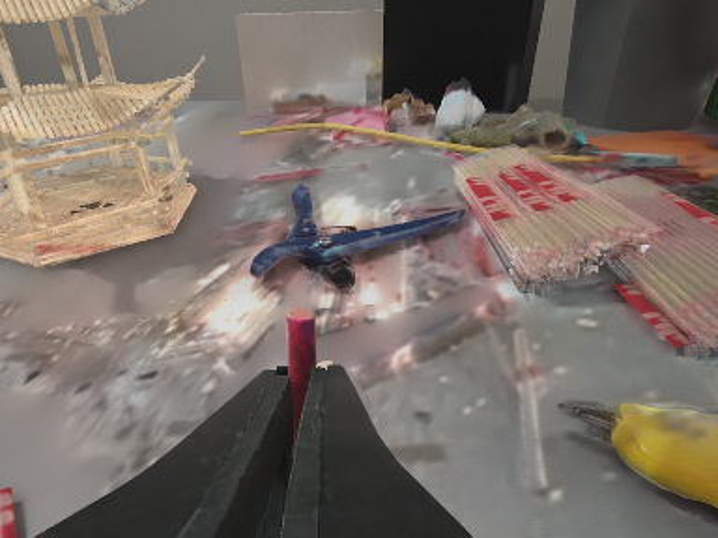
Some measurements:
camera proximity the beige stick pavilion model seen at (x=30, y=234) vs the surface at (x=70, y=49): the beige stick pavilion model seen at (x=30, y=234)
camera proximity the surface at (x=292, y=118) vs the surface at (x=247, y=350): the surface at (x=247, y=350)
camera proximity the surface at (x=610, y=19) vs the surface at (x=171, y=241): the surface at (x=171, y=241)
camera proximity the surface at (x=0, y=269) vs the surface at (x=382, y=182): the surface at (x=0, y=269)
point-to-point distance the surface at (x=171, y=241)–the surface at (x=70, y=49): 125cm
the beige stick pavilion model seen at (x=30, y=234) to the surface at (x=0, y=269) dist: 5cm
